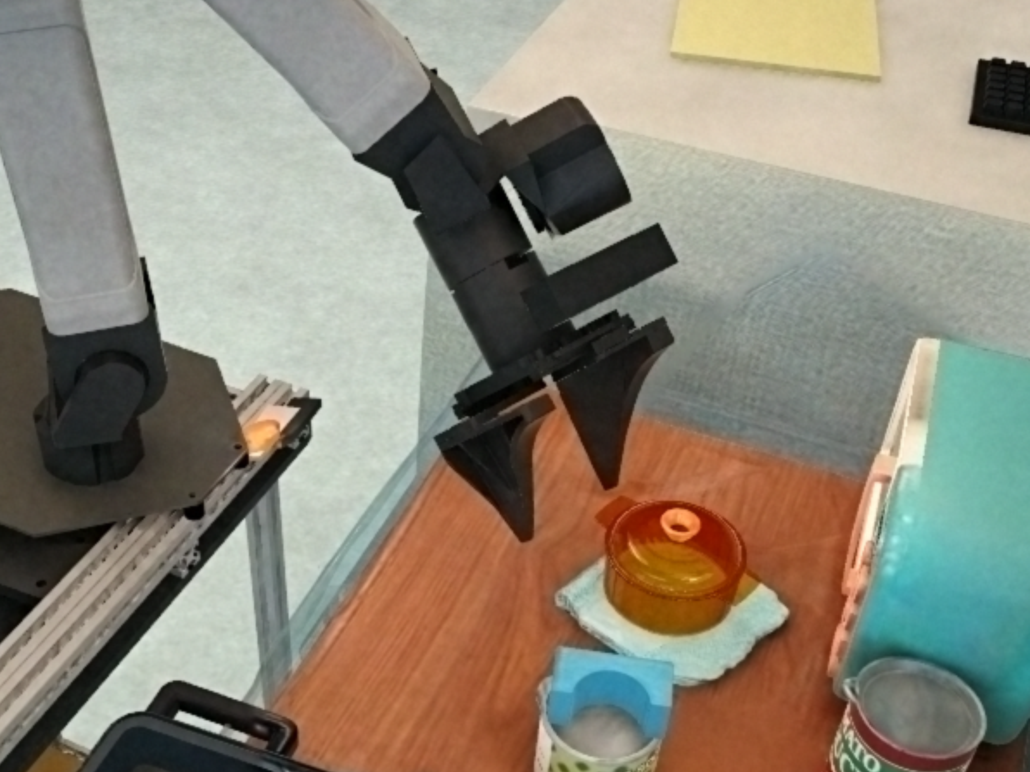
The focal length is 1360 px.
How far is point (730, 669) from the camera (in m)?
0.831
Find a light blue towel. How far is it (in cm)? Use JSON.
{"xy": [600, 617], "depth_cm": 84.7}
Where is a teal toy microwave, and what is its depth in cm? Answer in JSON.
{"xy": [977, 537], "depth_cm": 70.3}
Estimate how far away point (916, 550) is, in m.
0.708
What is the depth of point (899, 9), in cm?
149.9
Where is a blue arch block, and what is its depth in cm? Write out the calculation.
Position in the image: (650, 693)
Edge pixels: (551, 684), (672, 701)
Apparent span = sqrt((672 - 551)**2 + (701 - 684)**2) = 122 px
True span ~ 6.3 cm
Depth = focal length * true span / apparent span = 1360 * 6.3 / 122 = 70.2 cm
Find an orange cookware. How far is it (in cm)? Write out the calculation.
Position in the image: (709, 551)
Edge pixels: (605, 550), (746, 550)
Apparent span = 746 - 605 = 141 px
True span ~ 8.8 cm
Depth = focal length * true span / apparent span = 1360 * 8.8 / 141 = 84.9 cm
